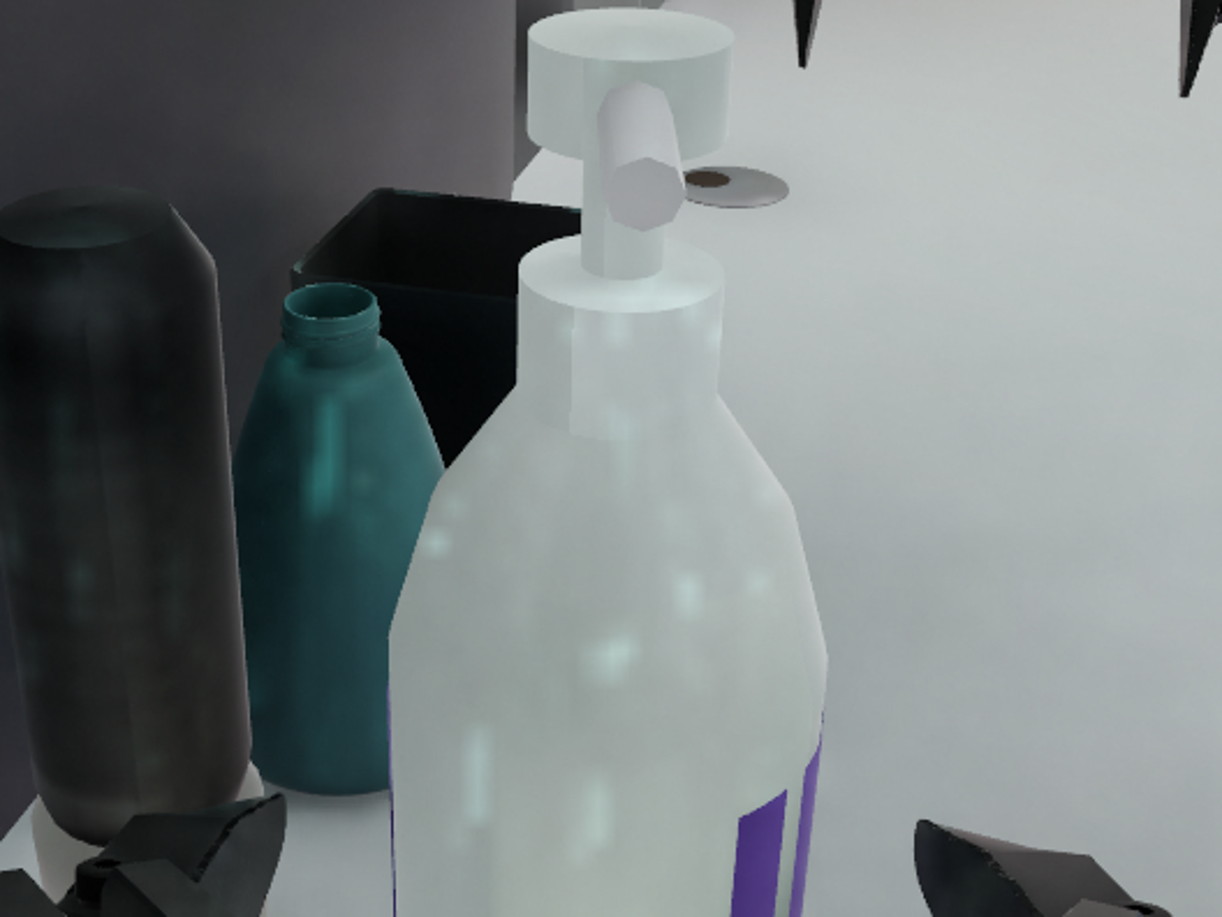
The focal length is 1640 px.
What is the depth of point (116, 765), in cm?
36.4
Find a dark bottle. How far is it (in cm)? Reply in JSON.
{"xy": [100, 675], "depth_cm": 35.3}
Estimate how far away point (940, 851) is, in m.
0.211
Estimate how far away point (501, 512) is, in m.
0.240
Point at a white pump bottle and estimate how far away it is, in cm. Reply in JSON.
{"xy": [598, 783], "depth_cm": 23.6}
